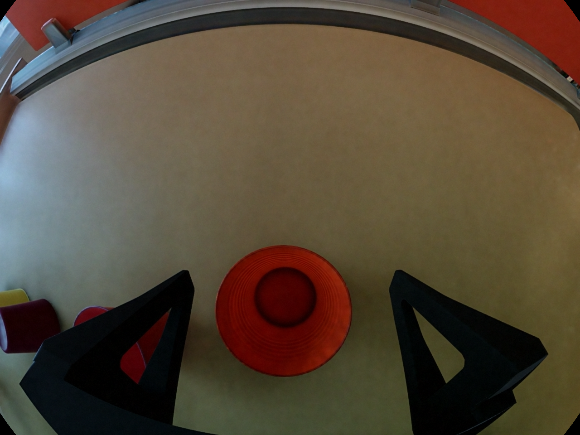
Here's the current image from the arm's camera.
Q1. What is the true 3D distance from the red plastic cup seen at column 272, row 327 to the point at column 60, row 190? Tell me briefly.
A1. Approximately 33.5 centimeters.

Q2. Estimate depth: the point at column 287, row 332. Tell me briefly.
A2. Somewhere near 18.3 centimeters.

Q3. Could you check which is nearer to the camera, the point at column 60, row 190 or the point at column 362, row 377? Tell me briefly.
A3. The point at column 362, row 377.

